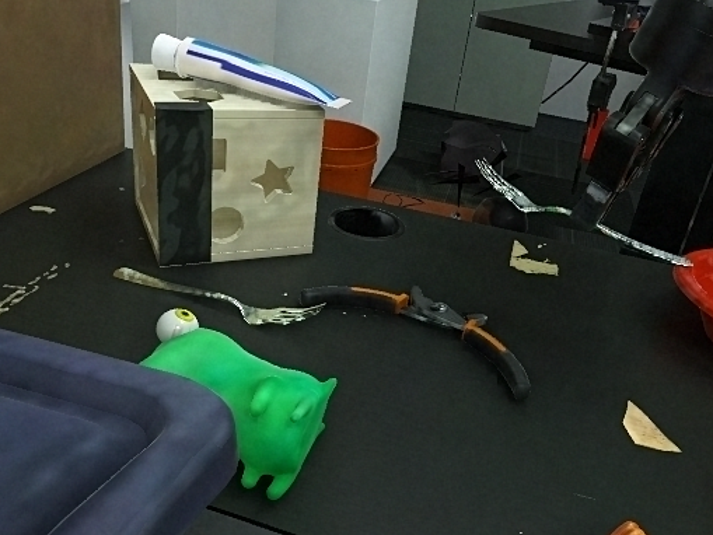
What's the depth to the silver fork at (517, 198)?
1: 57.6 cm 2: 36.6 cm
1
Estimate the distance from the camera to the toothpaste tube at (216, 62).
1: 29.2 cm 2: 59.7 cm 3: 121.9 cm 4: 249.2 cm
2
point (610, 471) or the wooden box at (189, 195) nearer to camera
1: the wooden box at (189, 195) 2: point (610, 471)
2
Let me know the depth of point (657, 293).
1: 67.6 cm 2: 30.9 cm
1
